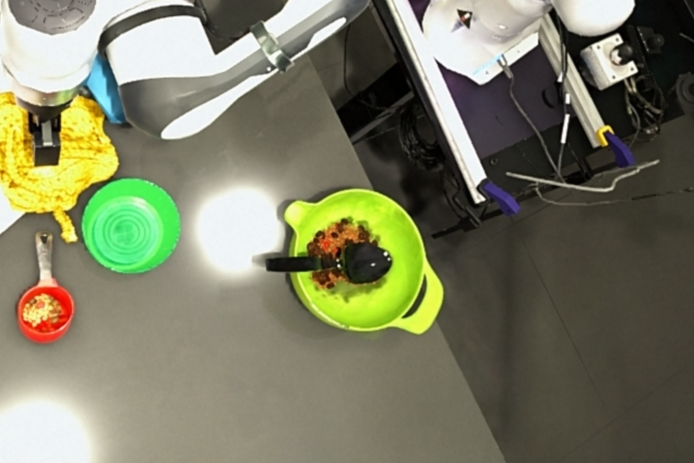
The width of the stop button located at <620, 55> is 0.10 meters.
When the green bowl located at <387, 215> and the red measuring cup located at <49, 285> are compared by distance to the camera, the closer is the red measuring cup.
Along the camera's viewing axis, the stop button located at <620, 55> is 1.53 meters out.
